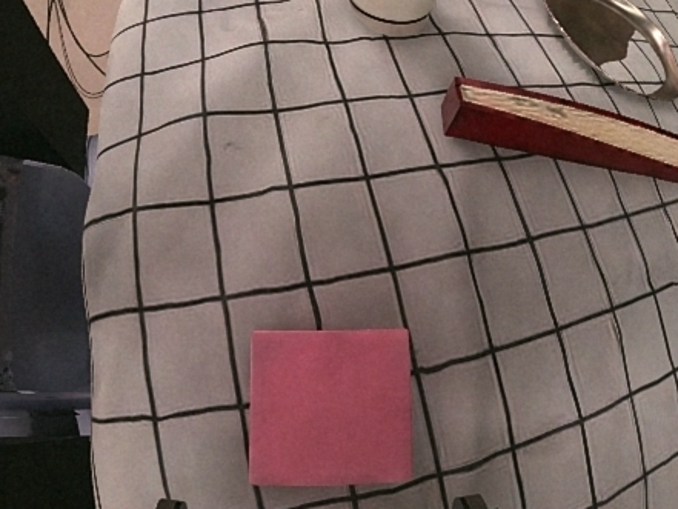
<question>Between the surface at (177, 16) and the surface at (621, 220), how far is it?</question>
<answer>approximately 0.303 metres</answer>
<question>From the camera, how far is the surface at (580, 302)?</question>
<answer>approximately 0.197 metres</answer>
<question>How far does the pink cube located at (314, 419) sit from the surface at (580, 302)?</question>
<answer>approximately 0.150 metres</answer>
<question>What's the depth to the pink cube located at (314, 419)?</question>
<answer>approximately 0.126 metres</answer>
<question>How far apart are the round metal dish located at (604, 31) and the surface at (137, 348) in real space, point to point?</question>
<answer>approximately 0.390 metres</answer>
